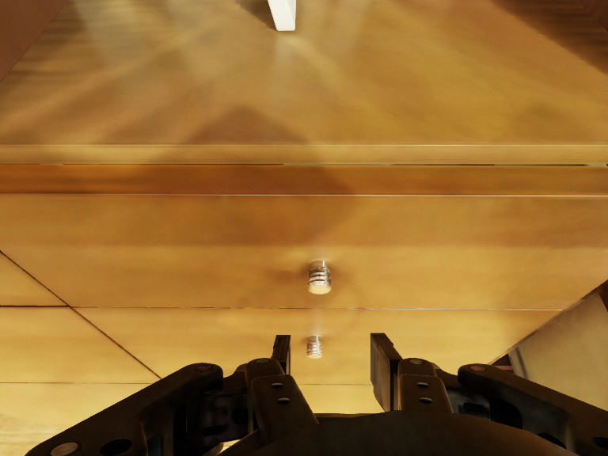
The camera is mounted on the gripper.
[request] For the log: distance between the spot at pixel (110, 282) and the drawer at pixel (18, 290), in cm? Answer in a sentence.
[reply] A straight line from the spot at pixel (110, 282) to the drawer at pixel (18, 290) would be 6.7 centimeters long.
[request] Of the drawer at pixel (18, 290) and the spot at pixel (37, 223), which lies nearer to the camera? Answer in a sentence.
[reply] Between the drawer at pixel (18, 290) and the spot at pixel (37, 223), the one more in the foreground is the spot at pixel (37, 223).
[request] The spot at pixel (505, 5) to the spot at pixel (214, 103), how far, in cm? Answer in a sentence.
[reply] A string stretched from the spot at pixel (505, 5) to the spot at pixel (214, 103) would measure 20.1 centimeters.
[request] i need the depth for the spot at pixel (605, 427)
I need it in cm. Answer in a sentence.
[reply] Relative to the camera, the spot at pixel (605, 427) sits at a depth of 8.2 centimeters.
